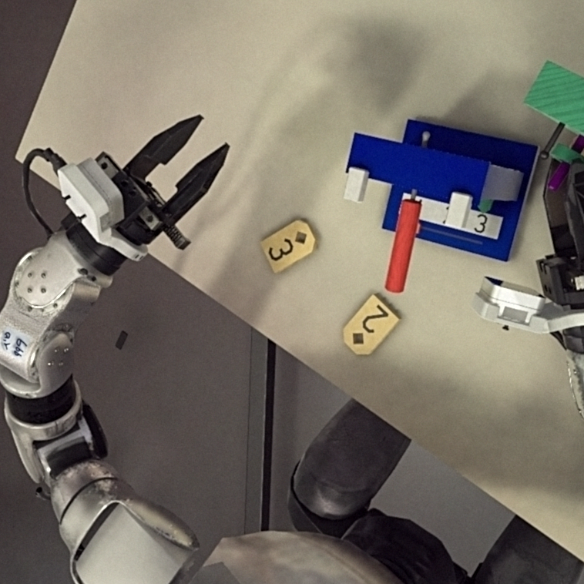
(1) Which sits in front relative to the camera, point column 308, row 490 or point column 568, row 165?
Solution: point column 568, row 165
(2) Please estimate how far point column 568, row 165 lies from point column 138, row 16. Answer in cm. Just the number.
Solution: 53.0
(3) What's the camera's distance to point column 338, row 370, in cm? Just the number.
Solution: 85.5
(4) Estimate how far from the lens point column 245, row 310 is. Answer in cm. Just the number.
Solution: 89.7
(5) Straight-line distance, point column 78, row 106 to point column 308, row 490, in cm? Just the number.
Solution: 51.3
(6) Find which of point column 138, row 16 and point column 465, row 107 lies farther from the camera.
Solution: point column 138, row 16
(7) Depth of point column 78, row 106 from the viewer, in cm? Just the number.
Solution: 97.3
